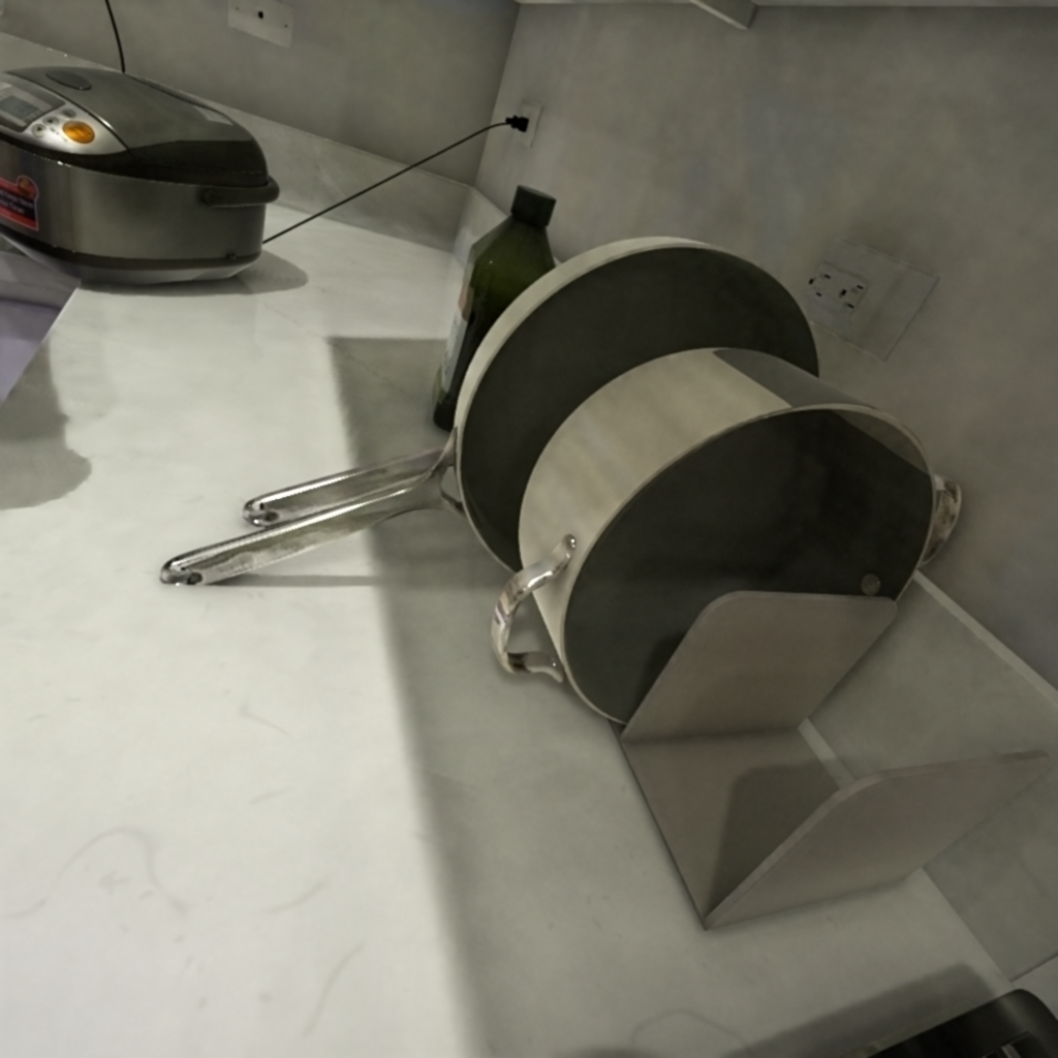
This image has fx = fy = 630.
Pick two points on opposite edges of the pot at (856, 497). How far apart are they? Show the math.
Actual size ≈ 27.9 cm
Edges: (495, 607), (901, 423)
Size in the image = √((901 − 495)² + (607 − 423)²) = 446 px
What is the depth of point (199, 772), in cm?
34.0
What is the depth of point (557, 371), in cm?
51.0
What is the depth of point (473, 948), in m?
0.31
